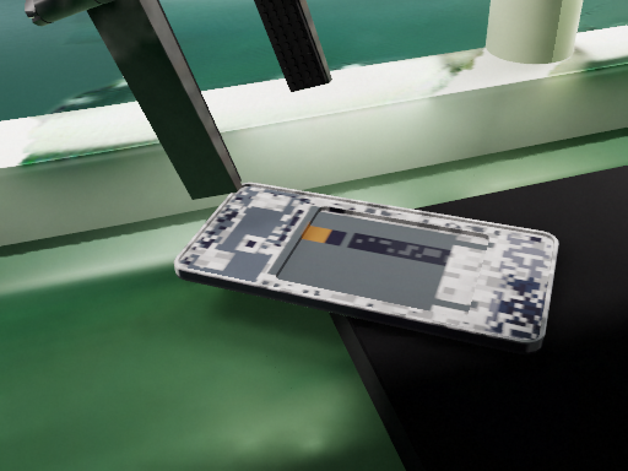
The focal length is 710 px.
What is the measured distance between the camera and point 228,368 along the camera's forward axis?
30.9cm

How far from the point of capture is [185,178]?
0.268 metres

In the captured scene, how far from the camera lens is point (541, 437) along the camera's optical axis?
0.816ft

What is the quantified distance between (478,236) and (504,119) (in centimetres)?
13.1

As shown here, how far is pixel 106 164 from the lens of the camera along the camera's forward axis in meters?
0.379

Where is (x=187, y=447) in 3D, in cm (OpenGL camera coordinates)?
(-4.9, -8.2, -27.6)

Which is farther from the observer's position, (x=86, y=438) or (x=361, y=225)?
(x=361, y=225)

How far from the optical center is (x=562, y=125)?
45.9cm

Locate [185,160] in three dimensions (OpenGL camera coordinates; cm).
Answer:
(-4.7, 2.8, -26.2)

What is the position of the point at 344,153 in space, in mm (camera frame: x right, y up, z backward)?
(18, 48, -421)

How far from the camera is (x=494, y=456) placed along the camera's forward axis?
24.3 cm

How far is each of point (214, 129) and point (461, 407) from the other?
0.136 meters

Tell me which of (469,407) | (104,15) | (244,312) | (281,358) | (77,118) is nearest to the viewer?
(104,15)

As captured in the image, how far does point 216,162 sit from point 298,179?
165mm

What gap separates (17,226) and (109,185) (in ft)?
0.178

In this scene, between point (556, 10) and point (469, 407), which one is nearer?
point (469, 407)

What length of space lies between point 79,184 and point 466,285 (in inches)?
8.31

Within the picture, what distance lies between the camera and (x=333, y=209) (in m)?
0.362

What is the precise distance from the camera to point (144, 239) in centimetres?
38.9

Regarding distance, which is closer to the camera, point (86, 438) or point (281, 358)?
point (86, 438)

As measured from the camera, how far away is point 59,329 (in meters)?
0.333

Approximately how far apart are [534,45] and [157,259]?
26.5cm

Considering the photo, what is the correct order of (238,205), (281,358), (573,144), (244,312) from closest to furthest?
(281,358), (244,312), (238,205), (573,144)
